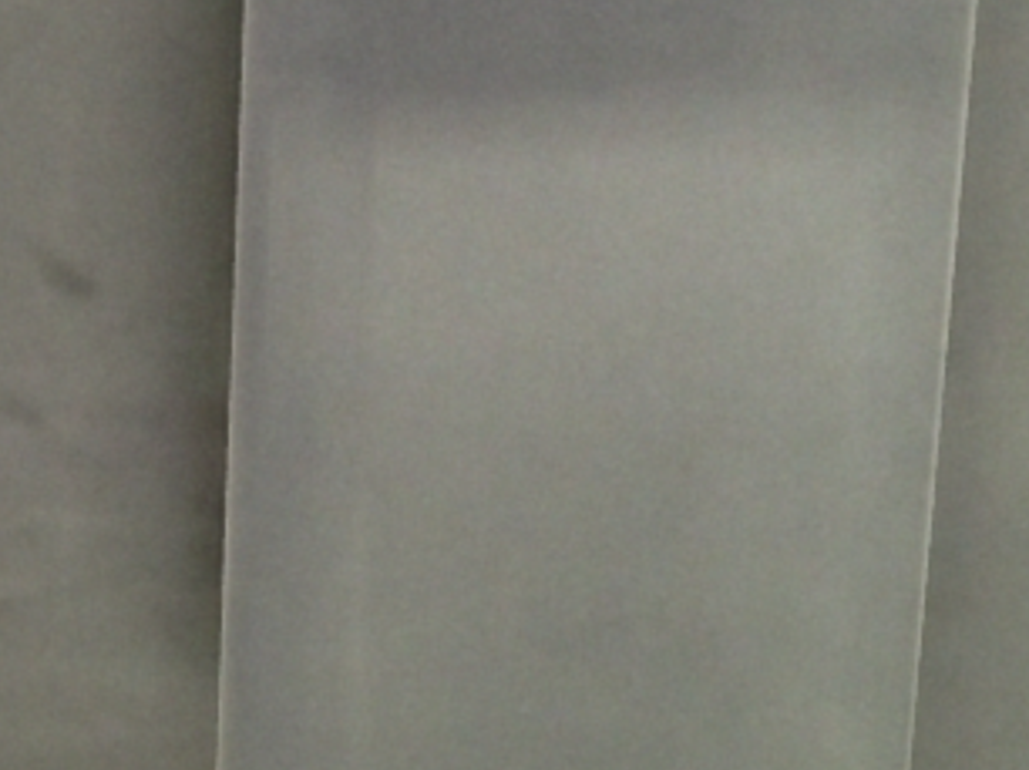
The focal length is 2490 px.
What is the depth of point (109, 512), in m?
0.168
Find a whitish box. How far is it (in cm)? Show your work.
Position in the image: (472, 381)
Opposite edges: (239, 144), (961, 170)
Size in pixels = √((961 − 239)² + (170 − 144)²) = 722 px
True size ≈ 3.9 cm
Distance from the camera = focal length × true size ÷ size in pixels = 2490 × 3.9 ÷ 722 = 13.5 cm
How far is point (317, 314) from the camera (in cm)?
13.3
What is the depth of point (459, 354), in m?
0.132
